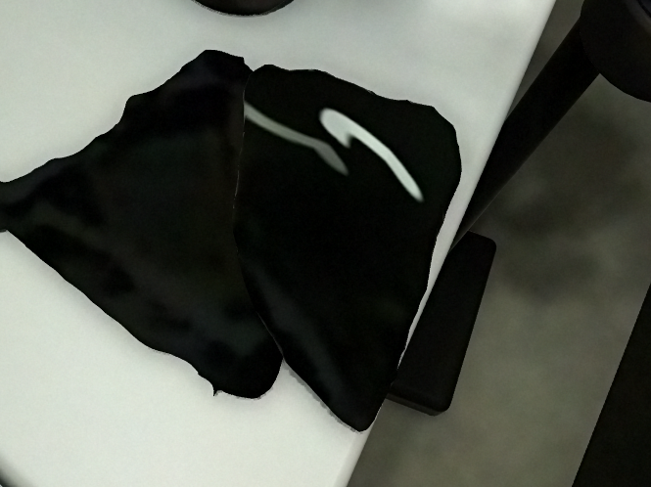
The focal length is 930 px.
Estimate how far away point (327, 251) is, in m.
0.317
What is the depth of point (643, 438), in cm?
121.3
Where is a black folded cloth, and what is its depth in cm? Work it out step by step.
Position in the image: (328, 152)
Edge pixels: (232, 218), (428, 278)
Apparent span = sqrt((428 - 232)**2 + (278 - 218)**2) = 205 px
Physical span ~ 7.3 cm
Depth = focal length * physical span / apparent span = 930 * 7.3 / 205 = 33.1 cm
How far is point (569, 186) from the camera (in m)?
1.345
